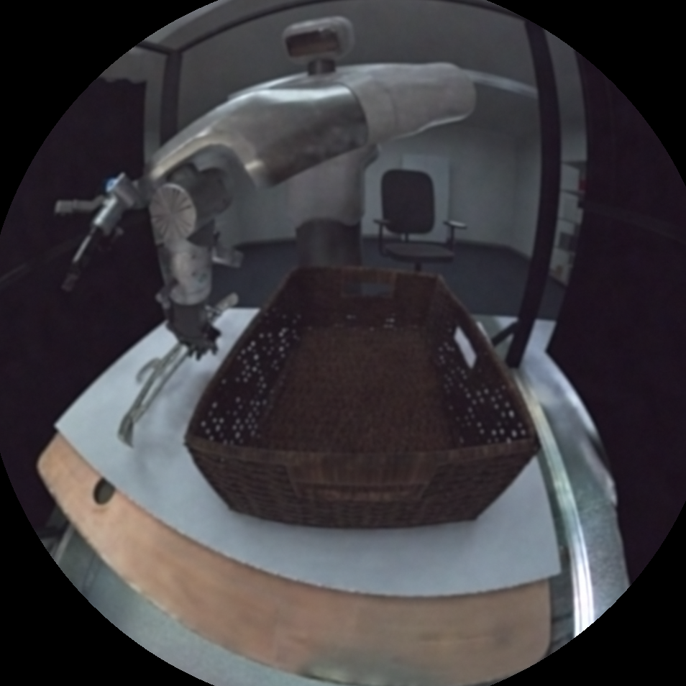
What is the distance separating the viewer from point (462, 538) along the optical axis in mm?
166

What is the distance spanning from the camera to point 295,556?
0.166 meters

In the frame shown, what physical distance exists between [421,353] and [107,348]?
175.7 cm

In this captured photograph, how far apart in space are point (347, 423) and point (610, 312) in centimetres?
142.2

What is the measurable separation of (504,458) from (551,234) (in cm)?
130.9

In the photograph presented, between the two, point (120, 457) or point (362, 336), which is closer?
point (120, 457)

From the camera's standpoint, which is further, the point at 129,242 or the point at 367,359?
the point at 129,242

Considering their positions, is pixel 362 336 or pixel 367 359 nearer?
pixel 367 359

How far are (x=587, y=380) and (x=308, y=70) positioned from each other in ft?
5.706

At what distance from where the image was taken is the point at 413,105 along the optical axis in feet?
0.562

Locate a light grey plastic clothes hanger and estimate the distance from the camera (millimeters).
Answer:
[134,409], 263 millimeters

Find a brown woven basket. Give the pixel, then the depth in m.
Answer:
(318, 456), 0.139 m

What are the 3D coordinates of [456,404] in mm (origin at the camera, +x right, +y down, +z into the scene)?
(137, 75, 281)

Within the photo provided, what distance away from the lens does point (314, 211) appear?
0.511 m

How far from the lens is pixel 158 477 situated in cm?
22.1

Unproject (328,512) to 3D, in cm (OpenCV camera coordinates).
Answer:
(-1.3, 13.8, 17.5)

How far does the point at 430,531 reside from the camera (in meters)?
0.179

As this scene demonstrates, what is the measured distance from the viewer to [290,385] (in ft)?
1.161

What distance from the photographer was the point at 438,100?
0.562 feet
